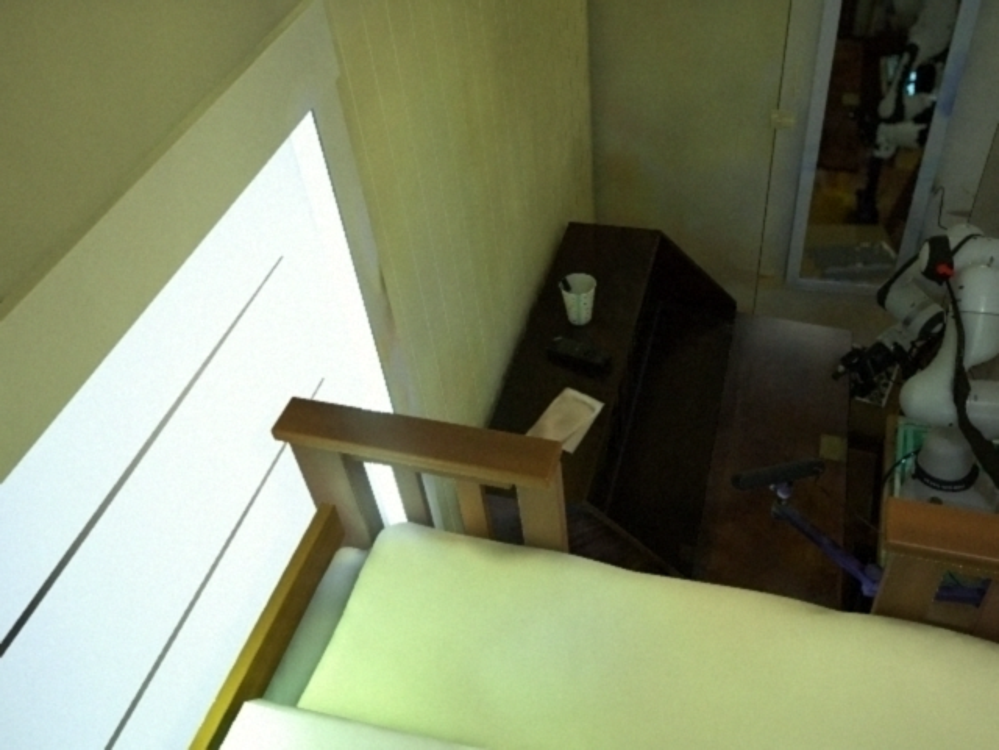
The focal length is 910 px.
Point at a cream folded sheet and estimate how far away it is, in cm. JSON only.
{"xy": [562, 422], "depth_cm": 211.4}
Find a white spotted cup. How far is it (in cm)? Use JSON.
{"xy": [583, 302], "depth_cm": 230.3}
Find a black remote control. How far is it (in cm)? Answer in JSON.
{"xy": [567, 353], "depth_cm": 225.3}
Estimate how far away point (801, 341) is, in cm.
262.1
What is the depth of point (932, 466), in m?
2.064
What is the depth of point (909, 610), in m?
1.042
